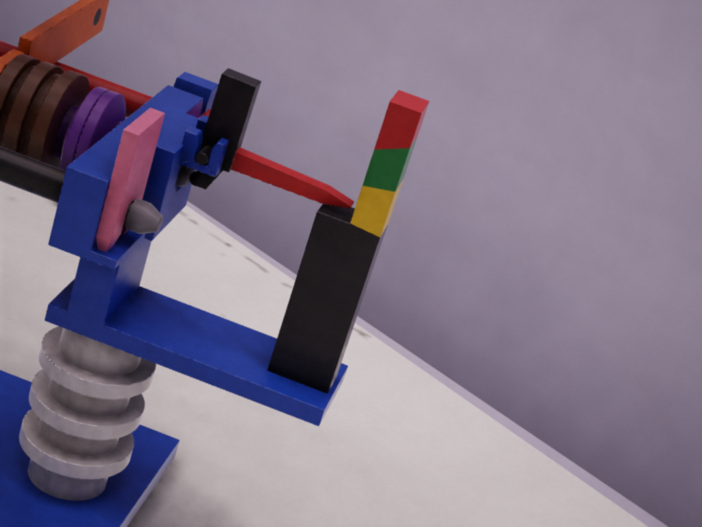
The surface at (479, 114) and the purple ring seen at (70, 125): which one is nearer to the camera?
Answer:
the purple ring seen at (70, 125)
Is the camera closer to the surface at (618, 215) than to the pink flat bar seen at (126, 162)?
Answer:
no
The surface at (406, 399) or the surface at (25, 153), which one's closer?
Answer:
the surface at (25, 153)
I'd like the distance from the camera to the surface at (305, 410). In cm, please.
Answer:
about 64.4 centimetres
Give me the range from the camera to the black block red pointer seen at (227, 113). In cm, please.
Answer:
about 62.5 centimetres
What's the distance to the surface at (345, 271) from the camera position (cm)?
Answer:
about 63.3 centimetres
